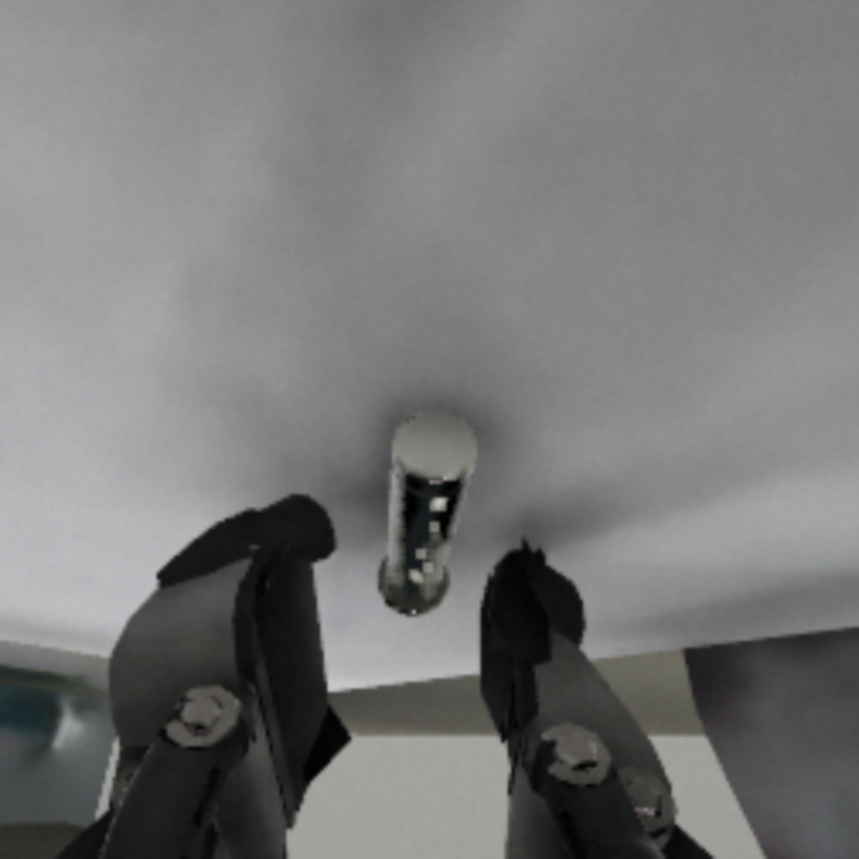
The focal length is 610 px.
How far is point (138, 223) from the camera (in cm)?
6.2
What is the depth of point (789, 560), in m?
0.127
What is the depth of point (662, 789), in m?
0.082
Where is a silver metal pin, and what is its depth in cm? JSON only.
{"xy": [417, 492], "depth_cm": 8.7}
